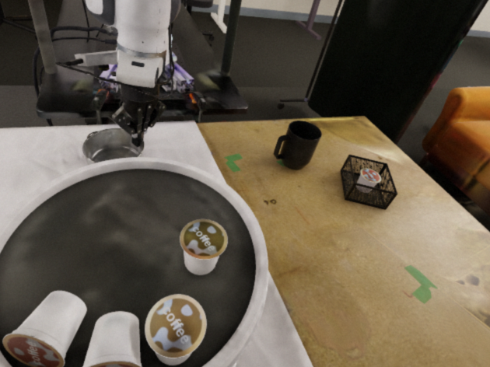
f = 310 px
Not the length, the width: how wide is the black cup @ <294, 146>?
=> 96mm
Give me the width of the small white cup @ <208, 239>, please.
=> 48mm
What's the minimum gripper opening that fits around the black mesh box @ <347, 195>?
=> 131mm
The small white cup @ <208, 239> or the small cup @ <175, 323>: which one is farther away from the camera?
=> the small white cup
